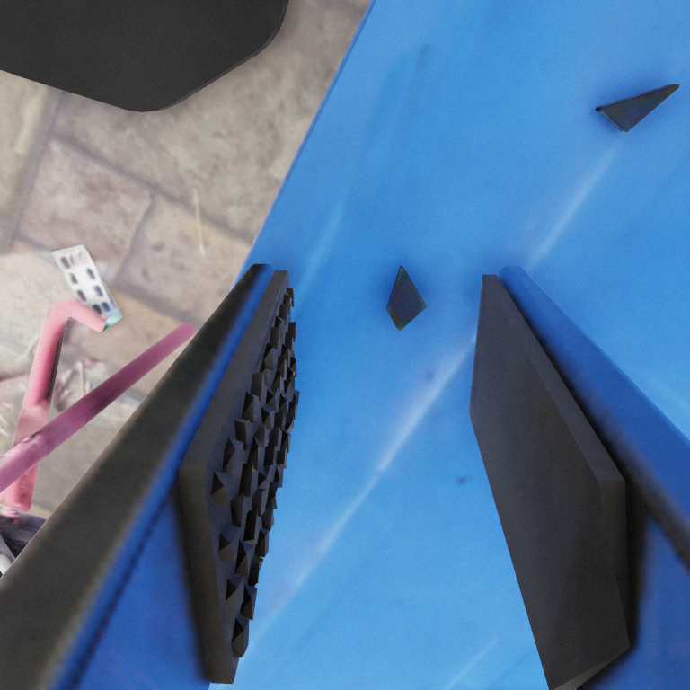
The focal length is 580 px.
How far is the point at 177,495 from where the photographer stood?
4.3cm

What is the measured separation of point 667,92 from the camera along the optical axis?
0.293 ft

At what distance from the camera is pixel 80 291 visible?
26.12 inches

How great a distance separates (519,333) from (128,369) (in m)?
0.521

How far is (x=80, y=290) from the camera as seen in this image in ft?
2.175

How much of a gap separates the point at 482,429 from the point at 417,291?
0.032 metres

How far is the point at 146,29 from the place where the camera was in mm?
522

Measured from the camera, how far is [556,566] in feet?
0.168

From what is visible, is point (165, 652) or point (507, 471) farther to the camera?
point (507, 471)

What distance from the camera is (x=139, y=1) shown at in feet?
1.684

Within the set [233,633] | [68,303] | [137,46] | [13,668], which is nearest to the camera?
[13,668]

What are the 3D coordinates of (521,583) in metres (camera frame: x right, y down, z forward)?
(0.019, 0.026, 0.062)

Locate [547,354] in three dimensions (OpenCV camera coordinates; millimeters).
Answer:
(22, 1, 62)

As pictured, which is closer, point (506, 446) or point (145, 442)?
point (145, 442)

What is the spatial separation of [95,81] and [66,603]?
61.6 cm

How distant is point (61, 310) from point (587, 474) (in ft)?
2.208

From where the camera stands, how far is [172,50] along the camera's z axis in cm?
52.9
